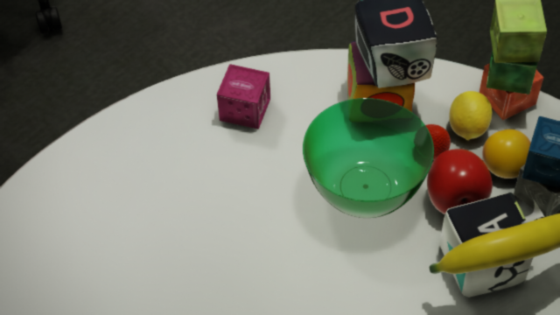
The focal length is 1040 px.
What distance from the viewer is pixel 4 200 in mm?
1278

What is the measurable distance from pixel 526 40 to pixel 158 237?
491mm

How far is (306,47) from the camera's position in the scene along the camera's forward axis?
7.900 feet

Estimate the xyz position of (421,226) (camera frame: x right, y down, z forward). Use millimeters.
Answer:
(168, 82, 1240)

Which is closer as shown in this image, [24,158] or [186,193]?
[186,193]

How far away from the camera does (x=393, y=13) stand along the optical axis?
4.033 ft

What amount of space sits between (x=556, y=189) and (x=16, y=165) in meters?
1.349

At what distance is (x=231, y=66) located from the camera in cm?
132.8

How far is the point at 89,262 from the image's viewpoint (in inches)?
48.14

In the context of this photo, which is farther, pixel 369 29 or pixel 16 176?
pixel 16 176

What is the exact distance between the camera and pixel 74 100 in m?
2.329

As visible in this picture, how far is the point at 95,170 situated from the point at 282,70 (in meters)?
0.283

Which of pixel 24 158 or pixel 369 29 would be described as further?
pixel 24 158

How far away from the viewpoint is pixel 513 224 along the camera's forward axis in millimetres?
1143

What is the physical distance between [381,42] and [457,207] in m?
0.210

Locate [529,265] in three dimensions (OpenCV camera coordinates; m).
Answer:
(0.277, 0.120, 1.155)

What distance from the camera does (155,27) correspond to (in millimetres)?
2457
